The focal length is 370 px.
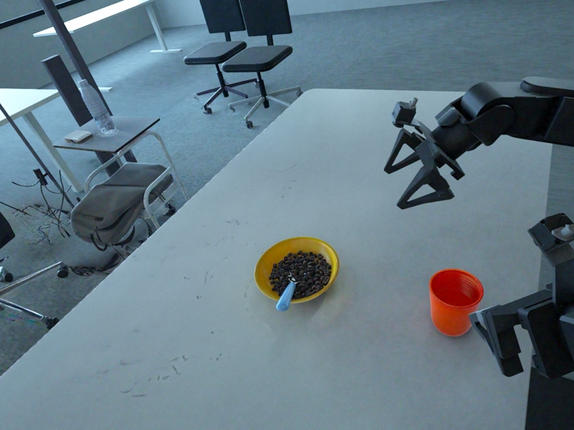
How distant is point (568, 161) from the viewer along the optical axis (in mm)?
1897

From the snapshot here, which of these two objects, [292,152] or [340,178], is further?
[292,152]

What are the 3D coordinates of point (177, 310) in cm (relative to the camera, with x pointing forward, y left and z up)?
(69.9, 20.7, -18.0)

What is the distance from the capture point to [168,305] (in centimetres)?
71.2

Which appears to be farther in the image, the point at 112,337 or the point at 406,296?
the point at 112,337

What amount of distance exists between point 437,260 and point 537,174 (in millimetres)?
334

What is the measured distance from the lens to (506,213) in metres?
0.722

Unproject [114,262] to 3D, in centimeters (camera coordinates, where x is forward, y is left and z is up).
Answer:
(199.6, 92.8, -25.5)

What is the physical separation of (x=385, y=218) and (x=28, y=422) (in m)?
0.719

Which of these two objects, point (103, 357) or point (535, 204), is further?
point (535, 204)

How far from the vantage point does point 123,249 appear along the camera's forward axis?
193.7 centimetres

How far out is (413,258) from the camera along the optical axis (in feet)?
2.239

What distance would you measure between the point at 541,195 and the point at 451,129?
0.345 meters

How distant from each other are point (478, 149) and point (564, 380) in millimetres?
604

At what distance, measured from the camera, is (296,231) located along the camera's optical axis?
80.3 centimetres

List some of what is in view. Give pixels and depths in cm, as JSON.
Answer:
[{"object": "yellow bowl", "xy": [262, 283], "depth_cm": 65.6}, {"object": "red cup", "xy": [454, 304], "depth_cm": 57.8}, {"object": "coffee beans", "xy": [281, 272], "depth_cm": 68.0}, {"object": "spoon", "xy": [284, 300], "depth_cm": 58.7}]

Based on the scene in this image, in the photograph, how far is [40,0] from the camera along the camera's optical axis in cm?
167.6

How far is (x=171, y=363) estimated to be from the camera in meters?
0.614
